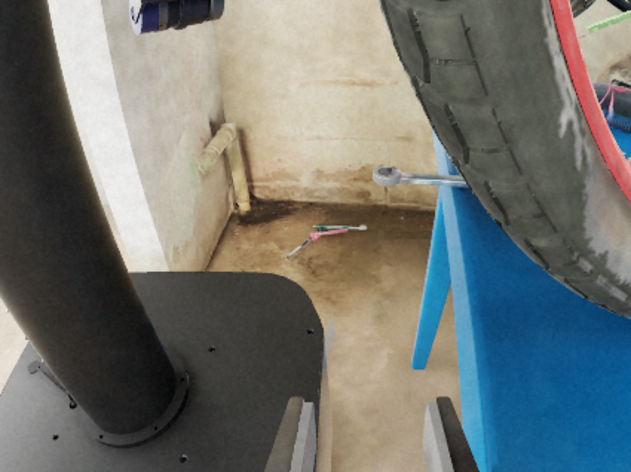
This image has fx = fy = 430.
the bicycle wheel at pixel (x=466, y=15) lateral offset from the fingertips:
3 cm to the right.
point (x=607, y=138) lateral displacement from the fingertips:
9 cm to the right.
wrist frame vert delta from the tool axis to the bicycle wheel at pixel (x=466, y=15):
12 cm up.
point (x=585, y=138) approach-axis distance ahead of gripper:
4 cm.
